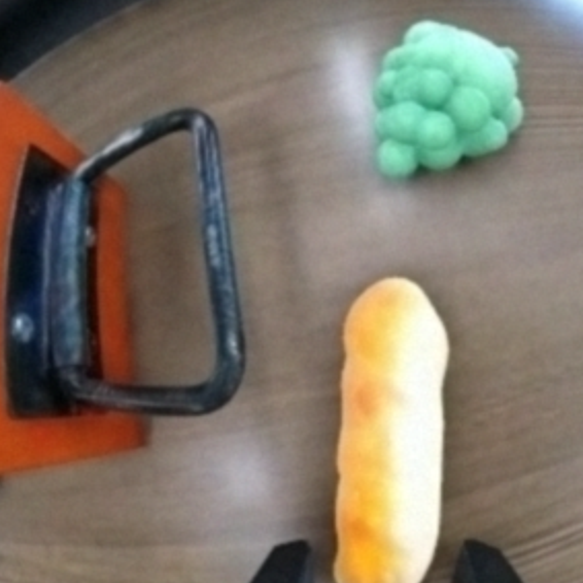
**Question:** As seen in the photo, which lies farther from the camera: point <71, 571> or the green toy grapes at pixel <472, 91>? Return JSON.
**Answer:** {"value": "point <71, 571>"}

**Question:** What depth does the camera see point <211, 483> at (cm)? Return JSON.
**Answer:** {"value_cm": 12.7}

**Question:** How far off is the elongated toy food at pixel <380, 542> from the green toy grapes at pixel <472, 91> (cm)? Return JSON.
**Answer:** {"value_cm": 14.4}

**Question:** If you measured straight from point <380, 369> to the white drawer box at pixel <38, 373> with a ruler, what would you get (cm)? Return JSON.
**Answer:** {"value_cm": 9.7}

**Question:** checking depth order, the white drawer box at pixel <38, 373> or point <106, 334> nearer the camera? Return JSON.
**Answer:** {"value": "white drawer box at pixel <38, 373>"}

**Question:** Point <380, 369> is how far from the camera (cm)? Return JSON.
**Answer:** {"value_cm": 9.7}

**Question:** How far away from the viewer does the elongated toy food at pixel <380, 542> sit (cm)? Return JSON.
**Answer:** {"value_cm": 8.6}

